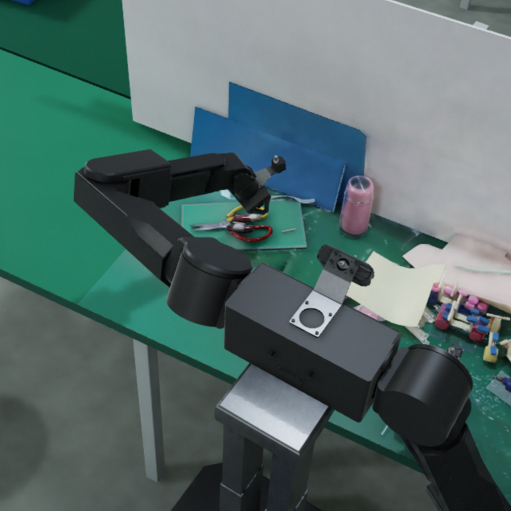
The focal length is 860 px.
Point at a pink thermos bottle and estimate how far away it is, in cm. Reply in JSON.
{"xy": [350, 221], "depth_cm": 211.5}
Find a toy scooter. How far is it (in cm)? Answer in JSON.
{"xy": [479, 334], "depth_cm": 192.8}
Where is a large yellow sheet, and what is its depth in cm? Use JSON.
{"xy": [409, 297], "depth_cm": 199.2}
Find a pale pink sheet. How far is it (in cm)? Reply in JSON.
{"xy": [472, 254], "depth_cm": 209.5}
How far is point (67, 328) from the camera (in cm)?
278.6
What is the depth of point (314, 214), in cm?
219.1
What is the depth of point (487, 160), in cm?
193.3
